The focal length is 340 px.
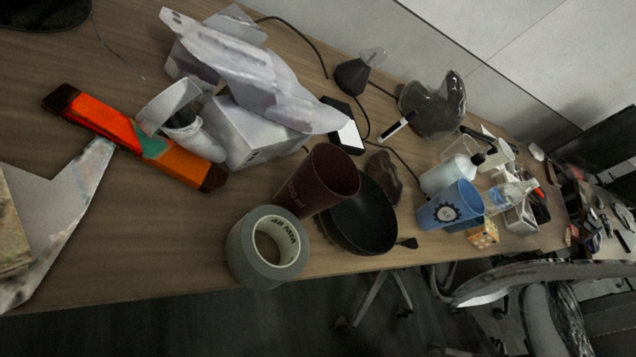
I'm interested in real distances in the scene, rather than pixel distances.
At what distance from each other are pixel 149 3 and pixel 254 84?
0.872ft

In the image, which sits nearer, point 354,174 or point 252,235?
point 252,235

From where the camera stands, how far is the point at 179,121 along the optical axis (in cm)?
46.4

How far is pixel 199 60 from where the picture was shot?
0.52 m

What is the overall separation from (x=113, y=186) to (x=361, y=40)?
798 mm

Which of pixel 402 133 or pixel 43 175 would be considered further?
pixel 402 133

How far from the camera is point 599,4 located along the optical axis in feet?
3.61

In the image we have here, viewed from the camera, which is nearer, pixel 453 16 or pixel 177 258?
pixel 177 258

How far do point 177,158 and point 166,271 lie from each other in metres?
0.15

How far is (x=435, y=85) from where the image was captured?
1.27 meters

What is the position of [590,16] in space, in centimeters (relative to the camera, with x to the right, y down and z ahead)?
(90.3, -54.0, 113.7)

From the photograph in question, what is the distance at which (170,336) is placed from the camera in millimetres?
1017

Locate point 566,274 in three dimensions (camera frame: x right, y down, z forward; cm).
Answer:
(58.7, 22.8, 81.1)

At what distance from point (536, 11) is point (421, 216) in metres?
0.80

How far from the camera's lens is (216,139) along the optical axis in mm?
526

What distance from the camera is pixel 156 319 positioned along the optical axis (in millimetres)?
1018

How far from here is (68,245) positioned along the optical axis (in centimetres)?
36.0
